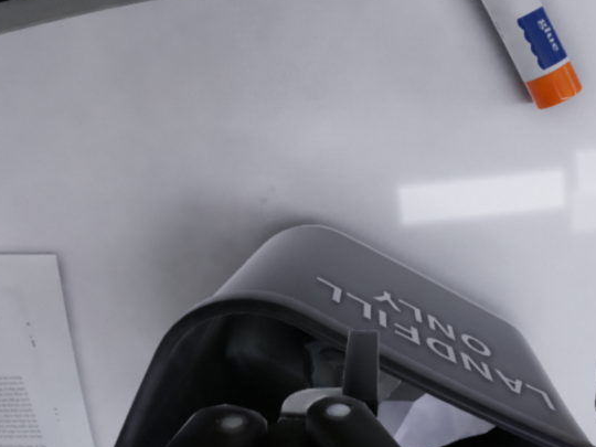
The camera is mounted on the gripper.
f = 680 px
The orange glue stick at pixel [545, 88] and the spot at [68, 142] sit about two hundred seventy millimetres from each other.
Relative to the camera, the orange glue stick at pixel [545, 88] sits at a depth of three hundred twenty-one millimetres.
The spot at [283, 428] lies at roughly one hundred twenty-three millimetres from the camera.
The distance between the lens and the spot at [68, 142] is three hundred eighty-eight millimetres.
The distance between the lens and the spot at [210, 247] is three hundred ninety-two millimetres.
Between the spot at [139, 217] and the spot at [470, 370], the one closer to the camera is the spot at [470, 370].
